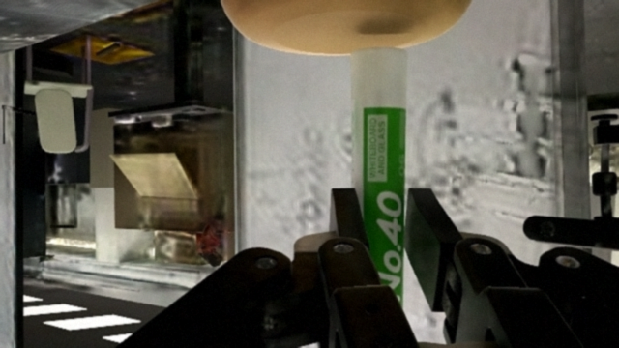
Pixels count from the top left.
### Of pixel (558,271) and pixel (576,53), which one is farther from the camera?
pixel (576,53)

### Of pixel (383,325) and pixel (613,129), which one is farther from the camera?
pixel (613,129)

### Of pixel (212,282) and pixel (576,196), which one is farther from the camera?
pixel (576,196)

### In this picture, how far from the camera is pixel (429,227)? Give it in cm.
approximately 14.3 cm

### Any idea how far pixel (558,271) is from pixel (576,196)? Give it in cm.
approximately 84.3 cm

